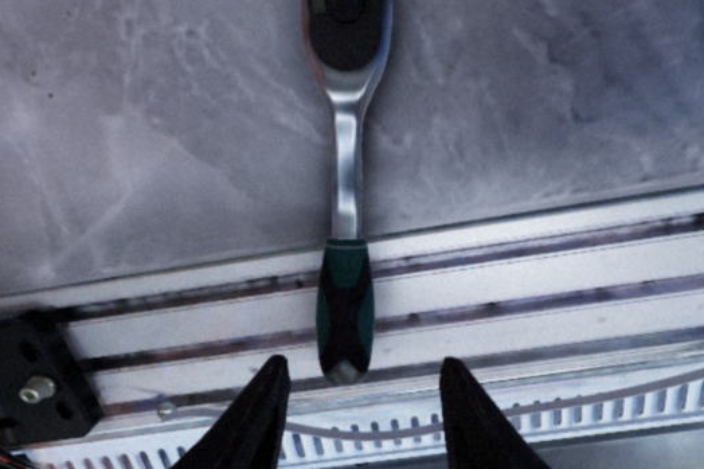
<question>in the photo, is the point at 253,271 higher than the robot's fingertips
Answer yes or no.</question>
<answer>Yes.</answer>
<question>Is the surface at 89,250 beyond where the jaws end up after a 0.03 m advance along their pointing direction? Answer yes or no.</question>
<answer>yes</answer>
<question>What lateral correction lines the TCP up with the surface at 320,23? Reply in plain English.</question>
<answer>Looks like 0.014 m left.</answer>
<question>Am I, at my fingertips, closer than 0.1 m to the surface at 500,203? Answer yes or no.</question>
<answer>yes</answer>
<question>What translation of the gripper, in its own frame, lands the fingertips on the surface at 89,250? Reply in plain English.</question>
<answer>You'd move 0.123 m left, 0.016 m up and 0.049 m forward.</answer>
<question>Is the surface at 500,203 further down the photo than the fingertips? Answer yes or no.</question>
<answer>No.</answer>
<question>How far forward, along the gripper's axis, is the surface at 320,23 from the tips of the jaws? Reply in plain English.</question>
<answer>Estimated 0.049 m.</answer>
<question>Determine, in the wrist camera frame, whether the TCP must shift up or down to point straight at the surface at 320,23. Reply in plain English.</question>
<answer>Needs to go up.</answer>
